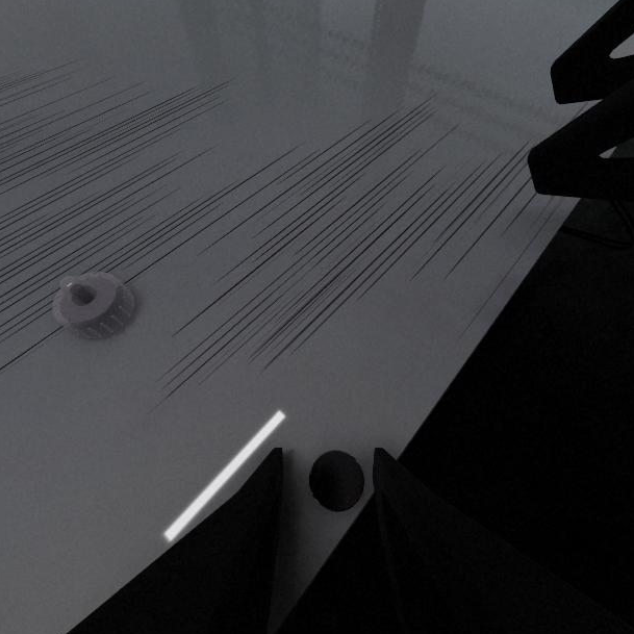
Note to self: check how much farther the spot at pixel (384, 260) is from the camera than the coin battery at (337, 477).
[A] 5.4 cm
[B] 3.2 cm
[C] 1.9 cm
Answer: [A]
Note to self: check how much farther the spot at pixel (16, 78) is from the camera than the spot at pixel (468, 298).
[A] 10.2 cm
[B] 5.0 cm
Answer: [A]
Note to self: check how much farther the translucent round cap at (94, 317) is from the camera than the spot at pixel (77, 578).
[A] 0.9 cm
[B] 0.5 cm
[C] 3.3 cm
[D] 1.8 cm
Answer: [C]
Note to self: check how much farther the spot at pixel (472, 203) is from the camera than the spot at pixel (372, 297).
[A] 5.8 cm
[B] 3.3 cm
[C] 1.9 cm
Answer: [B]
I'd like to know the distance between the spot at pixel (303, 323) and the coin battery at (337, 477).
[A] 6.7 cm
[B] 3.1 cm
Answer: [A]
From where this photo was taken, how far away is the spot at pixel (303, 323)?
[A] 1.7 cm
[B] 3.4 cm
[C] 7.0 cm
[D] 14.4 cm
Answer: [D]
distance the spot at pixel (16, 78) and the translucent round cap at (94, 317)
[A] 43.5 cm
[B] 18.1 cm
[C] 28.1 cm
Answer: [C]
